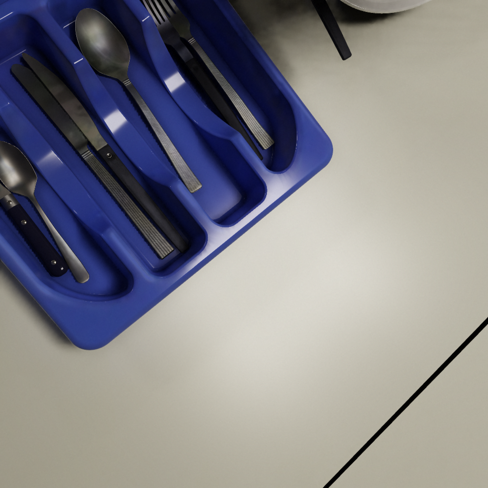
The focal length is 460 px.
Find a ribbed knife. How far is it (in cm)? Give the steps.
Position in the image: (107, 180)
Endpoints: (16, 63), (168, 254)
Span in the image = sqrt((168 - 16)^2 + (254 - 63)^2) = 244 px
Real span ≈ 20.8 cm
Depth = focal length * real span / span in the image = 460 * 20.8 / 244 = 39.2 cm
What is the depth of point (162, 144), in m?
0.42
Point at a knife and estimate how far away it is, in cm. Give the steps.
Position in the image: (56, 84)
Endpoints: (34, 58), (186, 250)
Span in the image = sqrt((186 - 34)^2 + (250 - 58)^2) = 245 px
Real span ≈ 21.0 cm
Depth = focal length * real span / span in the image = 460 * 21.0 / 245 = 39.4 cm
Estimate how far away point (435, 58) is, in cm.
51.8
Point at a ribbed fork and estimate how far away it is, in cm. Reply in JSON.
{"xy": [266, 139], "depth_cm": 45.3}
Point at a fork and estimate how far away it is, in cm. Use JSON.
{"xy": [180, 49], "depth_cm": 42.8}
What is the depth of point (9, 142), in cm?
39.5
